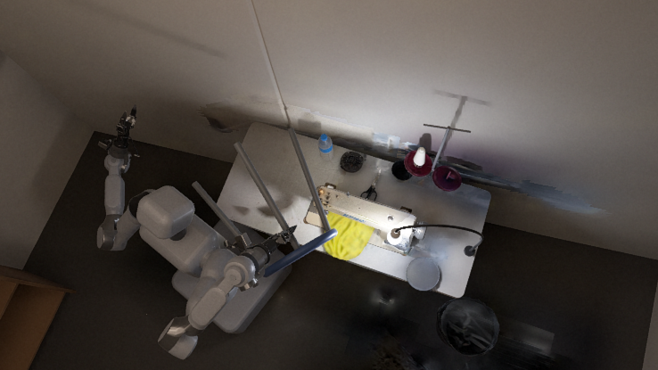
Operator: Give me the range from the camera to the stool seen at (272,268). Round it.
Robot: 1.8 metres.
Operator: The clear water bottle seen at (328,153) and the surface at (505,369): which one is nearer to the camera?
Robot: The clear water bottle seen at (328,153).
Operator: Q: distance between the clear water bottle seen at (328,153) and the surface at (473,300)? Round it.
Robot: 1.1 metres.
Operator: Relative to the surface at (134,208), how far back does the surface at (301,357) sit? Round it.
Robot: 0.9 metres.
